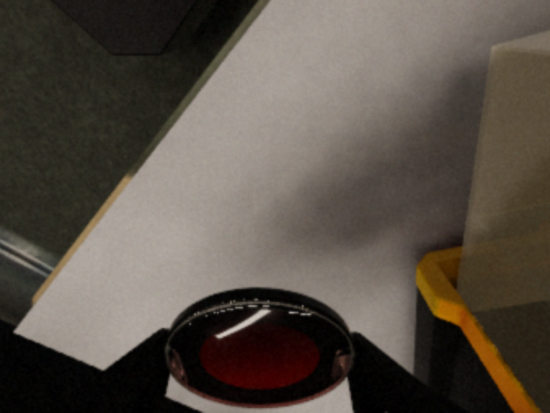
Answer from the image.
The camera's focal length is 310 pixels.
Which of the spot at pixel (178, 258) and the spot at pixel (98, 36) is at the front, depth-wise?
spot at pixel (178, 258)

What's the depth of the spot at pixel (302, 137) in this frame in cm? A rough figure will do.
16

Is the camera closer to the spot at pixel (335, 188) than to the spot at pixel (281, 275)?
yes

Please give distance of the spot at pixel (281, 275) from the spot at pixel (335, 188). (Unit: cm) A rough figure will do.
7

